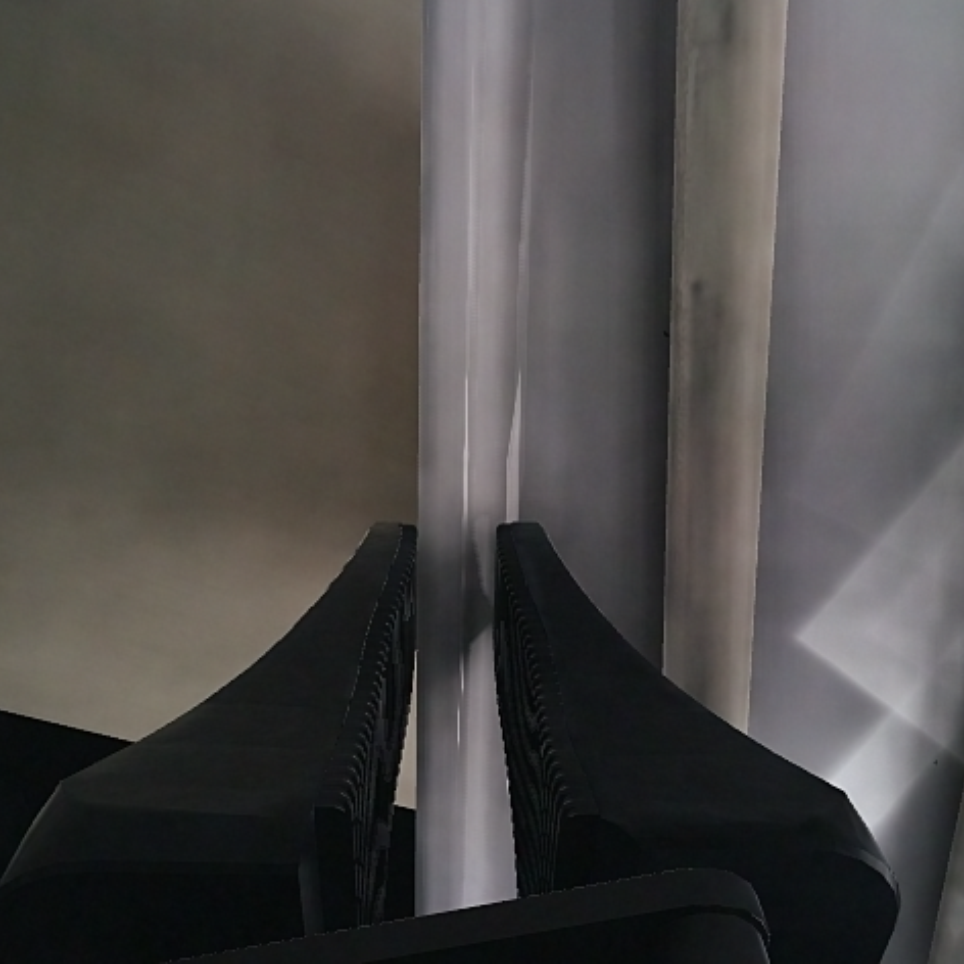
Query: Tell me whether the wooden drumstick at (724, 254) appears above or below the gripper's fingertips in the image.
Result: The wooden drumstick at (724, 254) appears above the gripper's fingertips in the image.
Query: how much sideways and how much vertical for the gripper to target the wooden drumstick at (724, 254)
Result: In the wrist camera view, aligning the jaws with the wooden drumstick at (724, 254) takes a move of 1.5 inches right and 1.9 inches up.
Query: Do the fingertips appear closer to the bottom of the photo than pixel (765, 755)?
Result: No.
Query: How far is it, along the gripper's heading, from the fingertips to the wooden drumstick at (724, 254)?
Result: Projected onto the approach axis, the distance from the fingertips to the wooden drumstick at (724, 254) comes to 0.4 inches.
